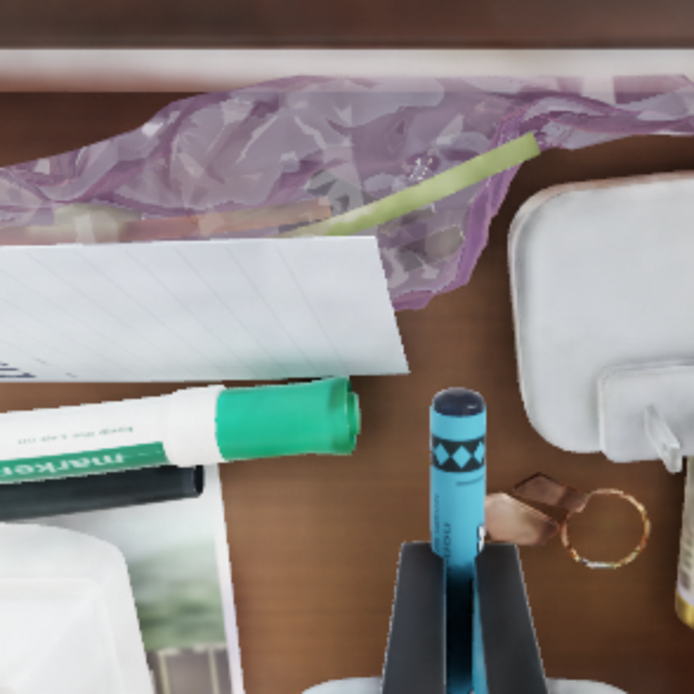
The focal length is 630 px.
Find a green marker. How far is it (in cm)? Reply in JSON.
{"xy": [119, 433], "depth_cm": 13.5}
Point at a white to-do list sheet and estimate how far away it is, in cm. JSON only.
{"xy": [345, 303], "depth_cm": 10.8}
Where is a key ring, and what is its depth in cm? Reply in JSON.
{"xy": [562, 499], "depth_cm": 15.8}
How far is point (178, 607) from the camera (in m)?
0.165
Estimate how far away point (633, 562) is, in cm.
16.6
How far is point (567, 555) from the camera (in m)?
0.166
